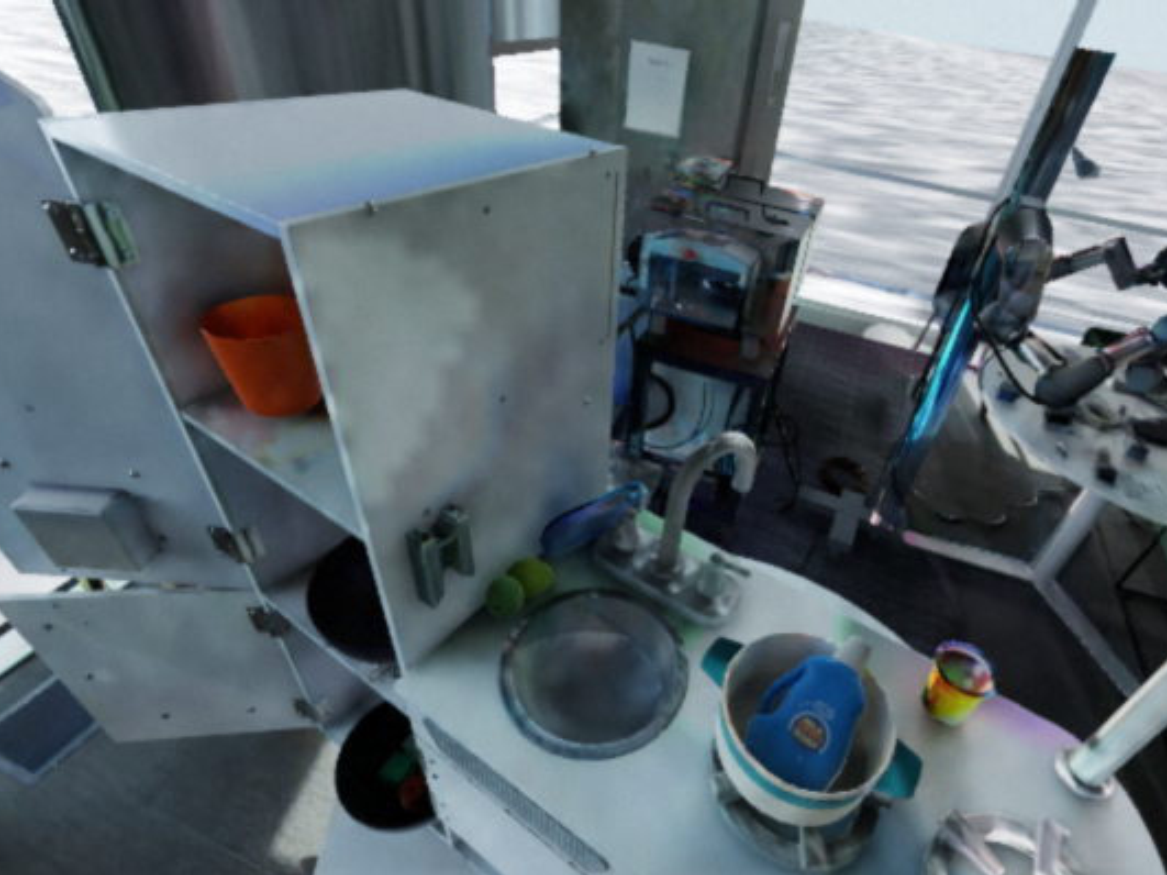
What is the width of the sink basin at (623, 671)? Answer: About 16.4cm
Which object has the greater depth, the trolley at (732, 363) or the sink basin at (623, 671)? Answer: The trolley
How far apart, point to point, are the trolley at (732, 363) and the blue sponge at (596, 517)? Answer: About 134.4cm
